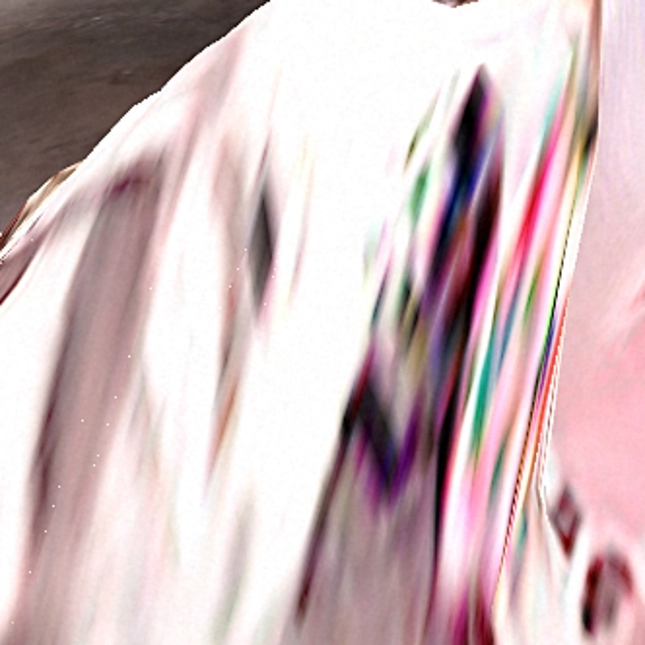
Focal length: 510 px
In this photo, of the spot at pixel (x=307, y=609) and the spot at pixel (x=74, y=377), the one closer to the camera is the spot at pixel (x=307, y=609).
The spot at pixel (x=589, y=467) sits 12 cm from the camera.
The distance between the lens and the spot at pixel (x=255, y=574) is 9 cm.
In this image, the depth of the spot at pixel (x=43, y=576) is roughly 11 cm.
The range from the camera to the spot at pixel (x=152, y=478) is 10 cm.
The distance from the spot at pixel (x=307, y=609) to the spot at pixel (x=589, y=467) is 8 cm.
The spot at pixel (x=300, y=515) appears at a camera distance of 10 cm.
